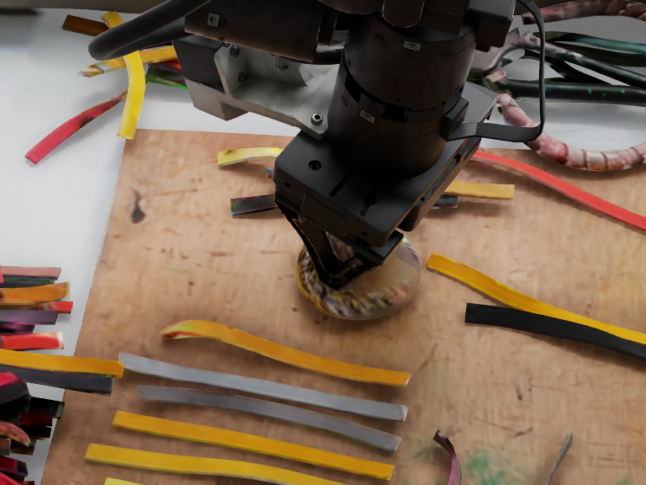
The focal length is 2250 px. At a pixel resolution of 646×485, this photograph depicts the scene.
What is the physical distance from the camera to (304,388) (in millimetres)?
1105

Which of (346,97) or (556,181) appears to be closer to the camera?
(346,97)

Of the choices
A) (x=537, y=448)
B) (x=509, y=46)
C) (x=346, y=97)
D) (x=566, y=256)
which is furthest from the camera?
(x=509, y=46)

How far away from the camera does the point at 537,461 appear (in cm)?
107.5

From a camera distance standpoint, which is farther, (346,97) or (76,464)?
(76,464)

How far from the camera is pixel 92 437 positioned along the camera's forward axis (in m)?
1.09

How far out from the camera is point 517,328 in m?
1.13

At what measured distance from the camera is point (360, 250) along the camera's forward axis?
1052mm

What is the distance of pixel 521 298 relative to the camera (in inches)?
44.71

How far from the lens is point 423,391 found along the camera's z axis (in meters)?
1.10

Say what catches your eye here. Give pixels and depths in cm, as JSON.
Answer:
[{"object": "yellow-orange strip", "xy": [496, 287], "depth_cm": 114.1}, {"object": "yellow strip", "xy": [246, 471], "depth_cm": 107.0}, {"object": "saffron strip", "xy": [135, 421], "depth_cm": 109.4}, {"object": "black strip", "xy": [237, 204], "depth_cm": 118.4}, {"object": "pale grey strip", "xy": [182, 374], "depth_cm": 111.3}]

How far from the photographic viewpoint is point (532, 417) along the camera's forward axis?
1092 mm

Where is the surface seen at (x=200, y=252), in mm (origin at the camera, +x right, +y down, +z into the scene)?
(-64, 5, 1169)

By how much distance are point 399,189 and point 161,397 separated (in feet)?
0.54

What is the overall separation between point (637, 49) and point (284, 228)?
23.0cm

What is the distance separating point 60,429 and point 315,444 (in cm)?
12.5

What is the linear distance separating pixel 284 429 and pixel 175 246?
0.437ft

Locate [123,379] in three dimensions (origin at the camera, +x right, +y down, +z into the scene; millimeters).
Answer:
(-99, 68, 1115)
